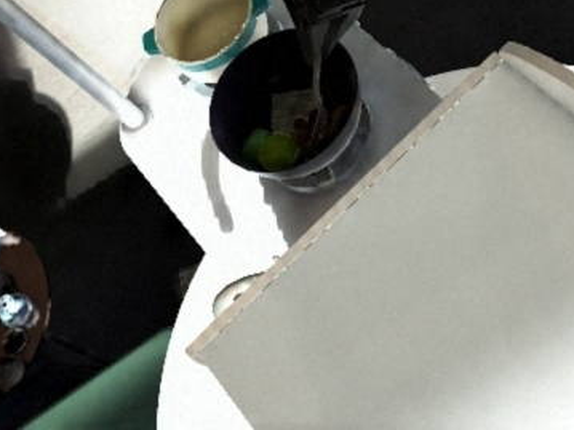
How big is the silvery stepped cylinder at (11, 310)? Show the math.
Actual size ≈ 6.8 cm
Edges: (0, 316), (30, 301)
Size in pixels = √((30 - 0)² + (316 - 301)²) = 34 px
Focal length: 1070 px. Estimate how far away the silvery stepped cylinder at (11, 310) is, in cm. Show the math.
Distance = focal length · actual size / size in pixels = 1070 · 6.8 / 34 = 214.0 cm
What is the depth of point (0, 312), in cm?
226.8
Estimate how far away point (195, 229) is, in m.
1.21
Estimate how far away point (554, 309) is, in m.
0.62
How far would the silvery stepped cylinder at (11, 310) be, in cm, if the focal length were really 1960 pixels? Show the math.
Distance = focal length · actual size / size in pixels = 1960 · 6.8 / 34 = 392.0 cm
